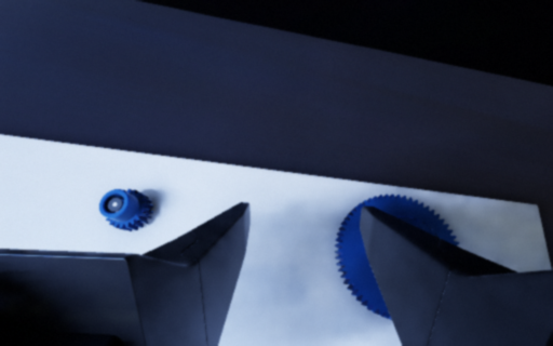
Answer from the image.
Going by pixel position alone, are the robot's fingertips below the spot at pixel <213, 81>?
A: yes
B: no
A
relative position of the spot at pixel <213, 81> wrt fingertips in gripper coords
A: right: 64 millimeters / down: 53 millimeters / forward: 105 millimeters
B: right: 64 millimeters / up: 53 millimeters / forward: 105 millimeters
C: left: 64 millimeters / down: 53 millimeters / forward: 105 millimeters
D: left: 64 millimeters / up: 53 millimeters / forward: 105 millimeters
D
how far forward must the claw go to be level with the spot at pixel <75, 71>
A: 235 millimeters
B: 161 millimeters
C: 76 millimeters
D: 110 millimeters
D
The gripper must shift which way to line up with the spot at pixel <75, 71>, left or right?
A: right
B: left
B
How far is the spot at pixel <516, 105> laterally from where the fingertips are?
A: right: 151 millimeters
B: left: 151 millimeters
A
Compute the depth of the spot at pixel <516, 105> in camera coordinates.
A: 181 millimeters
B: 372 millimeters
A
